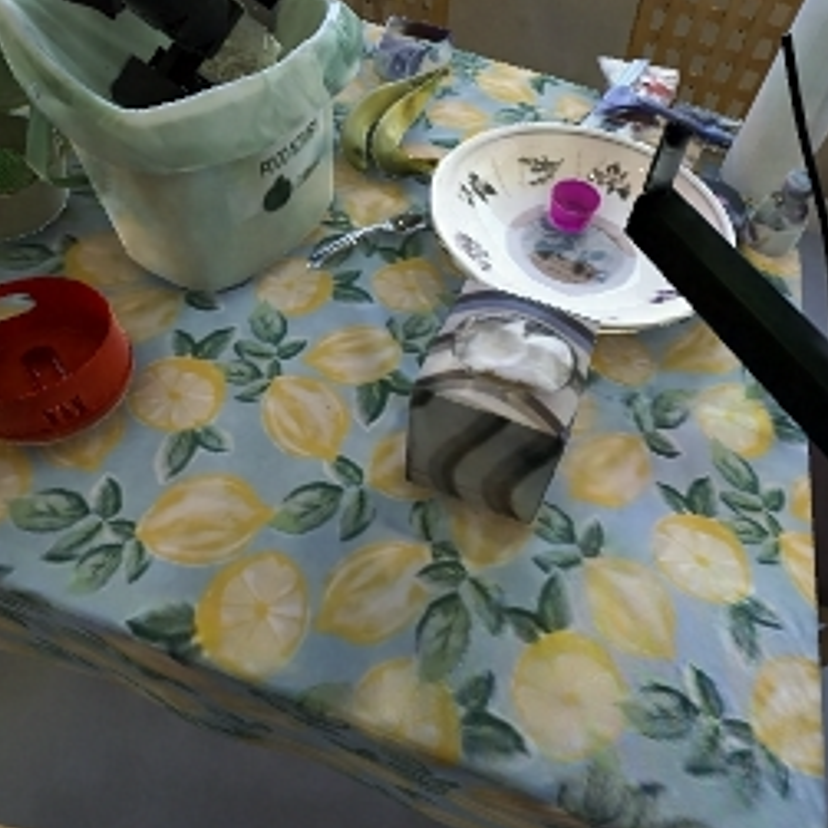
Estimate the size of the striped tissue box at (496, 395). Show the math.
True size: about 17.1 cm
Opposite edges: (461, 501), (529, 297)
Size in pixels = sqrt((529 - 461)^2 + (501 - 297)^2) = 215 px
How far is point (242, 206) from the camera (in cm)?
56.6
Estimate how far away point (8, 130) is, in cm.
64.8
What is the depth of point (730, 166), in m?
0.864
